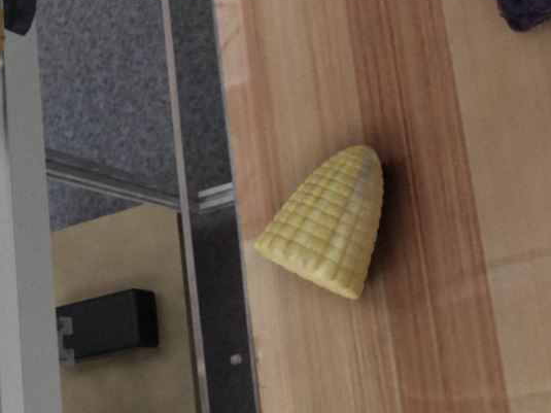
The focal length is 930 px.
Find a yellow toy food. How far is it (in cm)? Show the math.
Position in the image: (329, 239)
Endpoints: (302, 277), (368, 146)
Apparent size = sqrt((368 - 302)^2 + (277 - 146)^2) = 147 px
Real size: about 4.1 cm
Depth = focal length * real size / apparent size = 930 * 4.1 / 147 = 25.9 cm
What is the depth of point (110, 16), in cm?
118.3
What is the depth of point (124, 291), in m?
0.946
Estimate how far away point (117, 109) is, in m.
1.154
